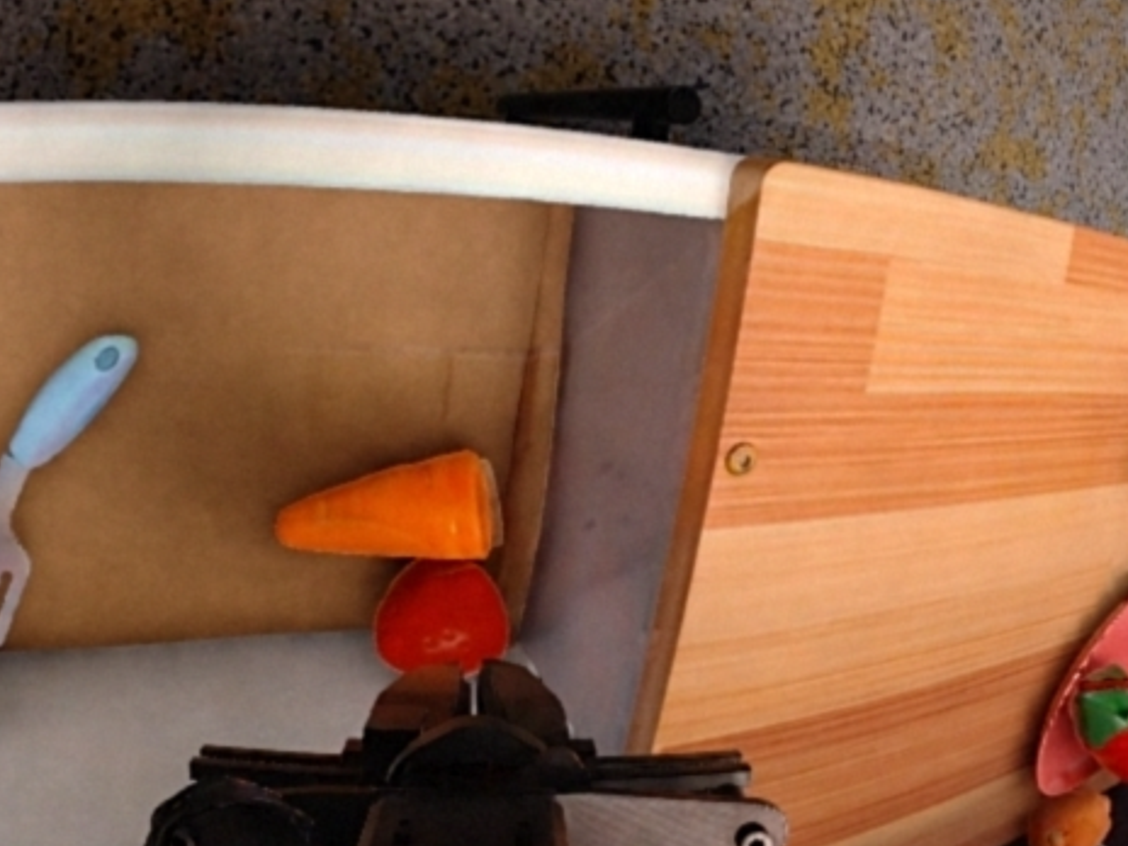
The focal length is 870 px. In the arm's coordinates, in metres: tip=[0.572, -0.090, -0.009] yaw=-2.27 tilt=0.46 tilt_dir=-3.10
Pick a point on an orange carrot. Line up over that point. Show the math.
Orange carrot: pixel (446, 521)
Going straight down, the gripper lands at: (392, 535)
Gap right in the picture ≈ 0.009 m
Gap up in the picture ≈ 0.018 m
Picture right, in the arm's axes = (cos(yaw), sin(yaw)) = (cos(-2.27), sin(-2.27)) = (-0.644, -0.765)
Picture up, in the arm's axes = (-sin(yaw), cos(yaw)) = (0.765, -0.644)
Move = gap right * picture right + gap up * picture up = 0.009 * (-0.644, -0.765) + 0.018 * (0.765, -0.644) = (0.008, -0.018) m
New position = tip + move = (0.572, -0.090) + (0.008, -0.018) = (0.580, -0.108) m
Length of the move = sqrt(0.008^2 + (-0.018)^2) = 0.01970 m
Lined up before moving (within 0.02 m)? 0.01970 < 0.02, so yes
